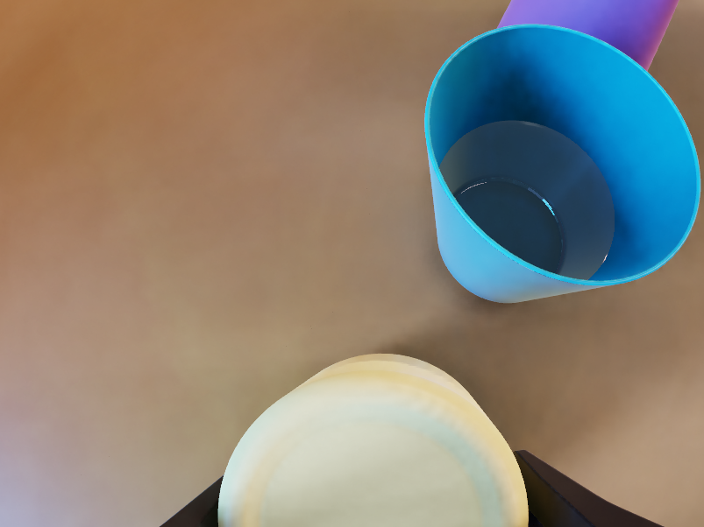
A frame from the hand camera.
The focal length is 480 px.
**What's the camera's distance to the blue plastic cup located at (533,159), in centimeters? Number only.**
16

**How far would I have to move to get from point (158,151) to the blue plastic cup located at (533,159) in a straight line, in centimeters? Number only.**
17

**Check whether the distance from the camera to the pale yellow plastic cup located at (434,503) is below 4.8 cm.**
no

**From where this photo was taken, how far away is point (158,151), in centimeters? Number only.**
22

**Which sits closer to the camera, point (278,420) or point (257,331), in this frame?**
point (278,420)

